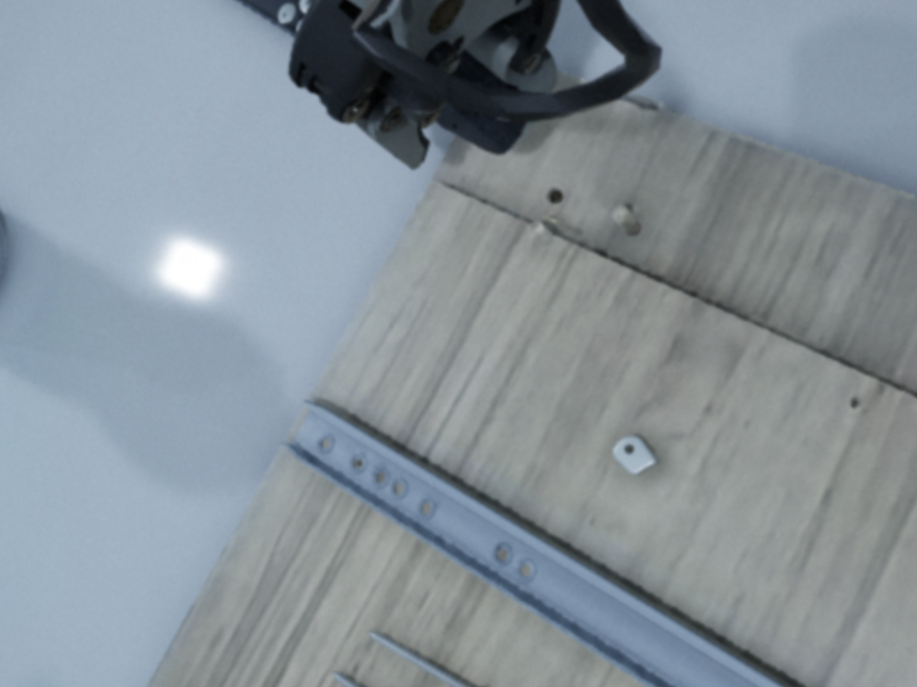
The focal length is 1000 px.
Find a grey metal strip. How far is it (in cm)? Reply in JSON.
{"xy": [726, 682], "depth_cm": 29.3}
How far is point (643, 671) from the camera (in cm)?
30.2
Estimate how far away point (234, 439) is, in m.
0.42
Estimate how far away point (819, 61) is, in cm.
36.9
